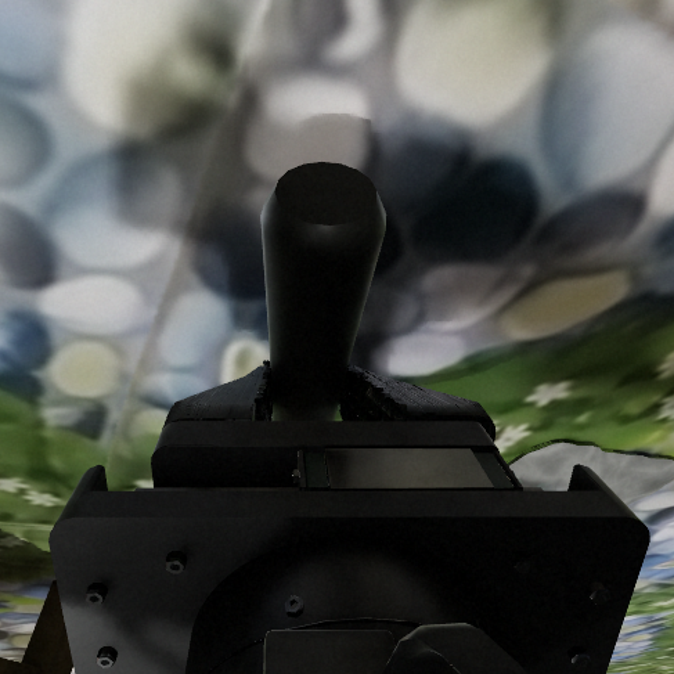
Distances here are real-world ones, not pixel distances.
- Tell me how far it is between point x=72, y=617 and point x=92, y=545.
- approx. 1.8cm
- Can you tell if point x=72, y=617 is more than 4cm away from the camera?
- yes
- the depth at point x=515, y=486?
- approx. 9.1cm
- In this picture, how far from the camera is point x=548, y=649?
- approx. 9.9cm
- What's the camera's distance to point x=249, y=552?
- approx. 8.1cm
